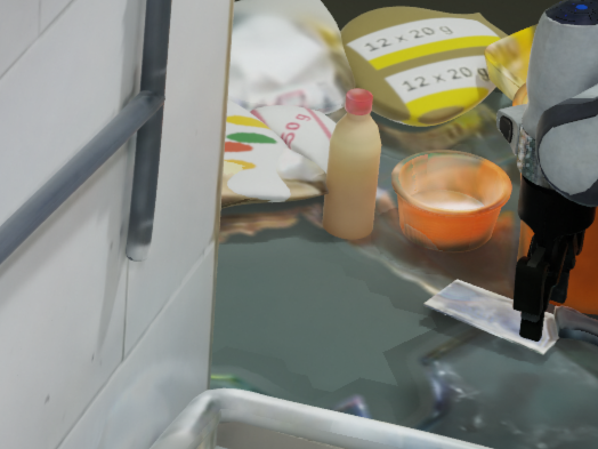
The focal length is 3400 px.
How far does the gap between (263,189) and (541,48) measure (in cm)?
49.5

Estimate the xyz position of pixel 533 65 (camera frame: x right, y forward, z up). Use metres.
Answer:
(0.218, 3.154, 0.147)

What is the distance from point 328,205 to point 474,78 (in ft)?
0.921

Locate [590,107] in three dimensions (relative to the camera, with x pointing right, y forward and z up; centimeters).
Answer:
(26.0, 302.2, 10.4)

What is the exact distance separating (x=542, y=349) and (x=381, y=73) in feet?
1.559

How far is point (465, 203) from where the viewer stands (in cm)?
361.5

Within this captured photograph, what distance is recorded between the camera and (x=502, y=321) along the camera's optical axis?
344.7 cm

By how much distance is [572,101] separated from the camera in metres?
3.054

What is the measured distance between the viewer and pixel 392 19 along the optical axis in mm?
3840

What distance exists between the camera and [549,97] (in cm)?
314.8

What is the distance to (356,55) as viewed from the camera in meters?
3.785

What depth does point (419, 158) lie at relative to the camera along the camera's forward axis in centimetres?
361.2

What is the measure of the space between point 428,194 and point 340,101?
16.5 centimetres

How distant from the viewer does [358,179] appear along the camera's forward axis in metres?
3.548
